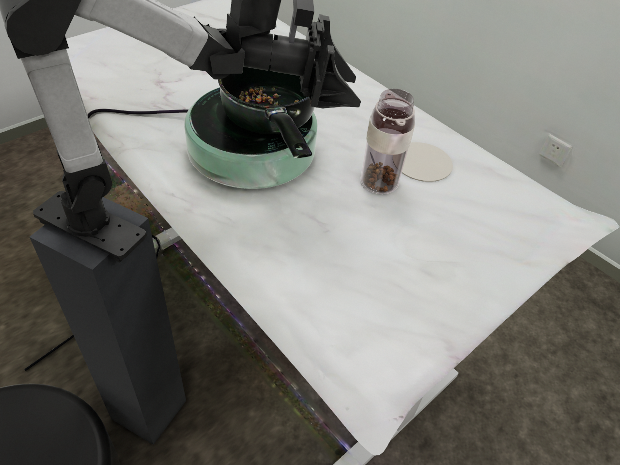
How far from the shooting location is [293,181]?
107.5 cm

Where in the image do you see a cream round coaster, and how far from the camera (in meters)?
(418,162), 1.138 meters

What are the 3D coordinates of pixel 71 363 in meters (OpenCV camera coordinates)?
(-0.682, 0.373, 1.558)

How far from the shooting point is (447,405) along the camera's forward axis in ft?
5.081

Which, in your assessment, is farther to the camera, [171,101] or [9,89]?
[9,89]

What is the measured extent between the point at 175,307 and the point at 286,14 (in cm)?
159.5

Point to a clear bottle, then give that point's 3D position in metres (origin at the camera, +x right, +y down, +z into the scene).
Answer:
[399,112], at (0.153, -0.206, 0.933)

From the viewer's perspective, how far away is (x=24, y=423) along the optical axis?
3.992ft

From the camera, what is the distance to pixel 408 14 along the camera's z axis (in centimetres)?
207.9

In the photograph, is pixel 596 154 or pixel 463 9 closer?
pixel 596 154

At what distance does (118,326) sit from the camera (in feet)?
3.402

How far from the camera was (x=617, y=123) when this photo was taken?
1.677 meters

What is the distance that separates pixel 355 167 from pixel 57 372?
3.437 ft

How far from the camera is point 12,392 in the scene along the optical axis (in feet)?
4.146

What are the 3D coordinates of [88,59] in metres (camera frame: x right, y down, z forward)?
(-0.540, -0.422, 1.329)

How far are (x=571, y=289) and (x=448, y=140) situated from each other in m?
0.980

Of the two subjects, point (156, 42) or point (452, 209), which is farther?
point (452, 209)

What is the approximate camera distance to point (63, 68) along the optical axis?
719mm

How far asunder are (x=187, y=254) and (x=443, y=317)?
1178 millimetres
